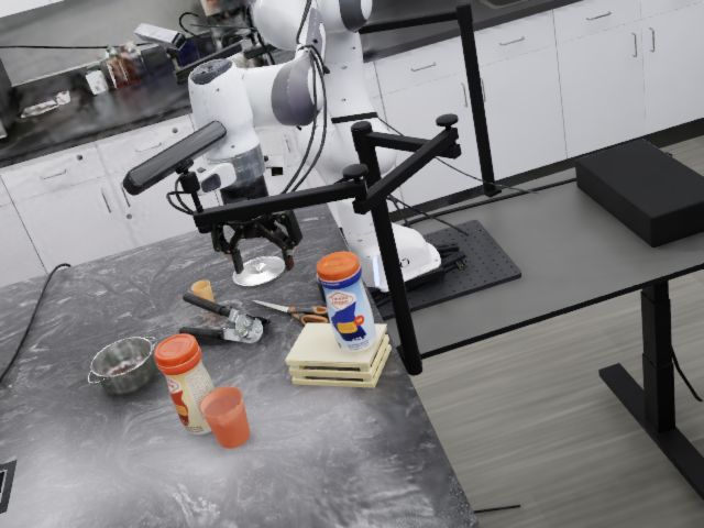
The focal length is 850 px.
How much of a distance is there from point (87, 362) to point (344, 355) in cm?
59.8

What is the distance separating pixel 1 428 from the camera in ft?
5.324

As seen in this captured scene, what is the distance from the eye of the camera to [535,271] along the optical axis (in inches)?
78.20

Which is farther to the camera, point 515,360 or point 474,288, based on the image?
point 515,360

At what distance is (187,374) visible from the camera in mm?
1414

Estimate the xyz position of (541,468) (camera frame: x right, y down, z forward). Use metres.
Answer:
(0.569, 0.612, 2.548)

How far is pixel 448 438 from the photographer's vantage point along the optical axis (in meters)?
2.738

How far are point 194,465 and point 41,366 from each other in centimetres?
54.5

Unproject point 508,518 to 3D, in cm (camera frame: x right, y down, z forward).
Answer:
(44.6, 72.4, 241.4)

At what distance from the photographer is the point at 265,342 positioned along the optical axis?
168.1cm

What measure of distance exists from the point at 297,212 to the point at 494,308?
565 millimetres

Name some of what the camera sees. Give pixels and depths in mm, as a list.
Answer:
- small silver metal pot (123, 369): 1705 mm
- orange cup (227, 425): 1398 mm
- blue canister (347, 318): 1446 mm
- black box (658, 183): 2041 mm
- cream-coloured canister (180, 385): 1422 mm

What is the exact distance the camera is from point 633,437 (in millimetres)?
2575

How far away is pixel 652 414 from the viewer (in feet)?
8.051

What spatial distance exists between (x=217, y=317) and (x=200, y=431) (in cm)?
37.4

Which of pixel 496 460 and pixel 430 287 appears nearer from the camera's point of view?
pixel 430 287

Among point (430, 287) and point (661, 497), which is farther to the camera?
point (661, 497)

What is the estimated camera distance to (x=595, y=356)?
2.922 metres
